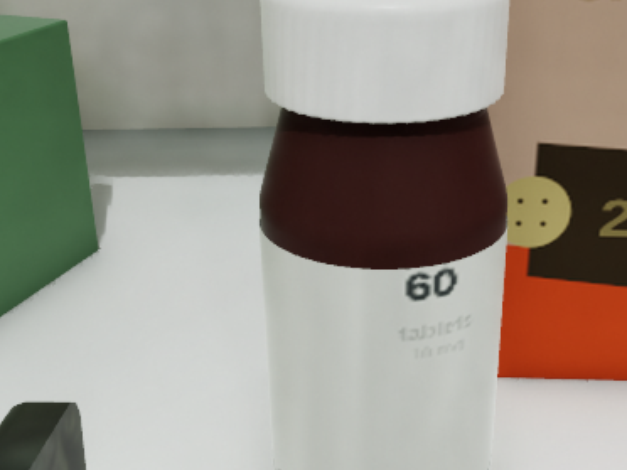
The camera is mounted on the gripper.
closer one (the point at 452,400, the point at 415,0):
the point at 415,0
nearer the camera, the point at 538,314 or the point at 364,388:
the point at 364,388
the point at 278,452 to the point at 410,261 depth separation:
3.4cm
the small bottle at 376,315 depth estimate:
17.3cm
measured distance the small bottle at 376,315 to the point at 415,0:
5.6cm
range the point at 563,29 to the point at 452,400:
9.0cm
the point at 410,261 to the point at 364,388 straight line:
2.8cm
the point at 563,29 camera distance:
21.5cm
